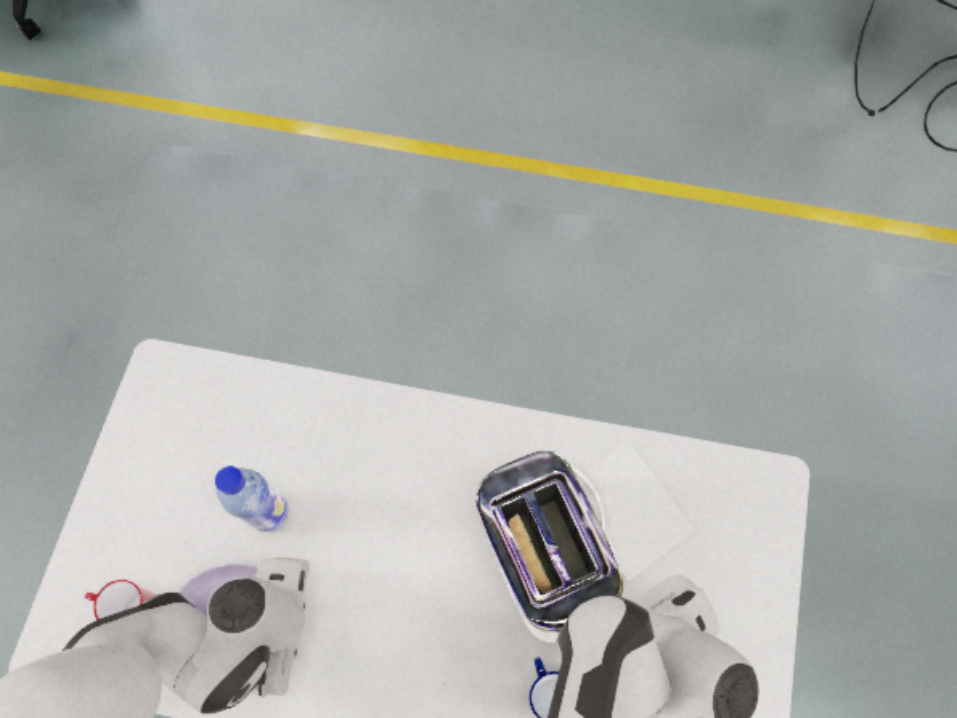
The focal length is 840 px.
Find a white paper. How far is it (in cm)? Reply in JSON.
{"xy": [633, 487], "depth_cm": 143.4}
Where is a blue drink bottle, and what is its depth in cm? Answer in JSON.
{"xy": [270, 506], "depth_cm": 133.2}
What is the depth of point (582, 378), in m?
2.227
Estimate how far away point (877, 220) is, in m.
2.398
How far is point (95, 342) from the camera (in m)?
2.263
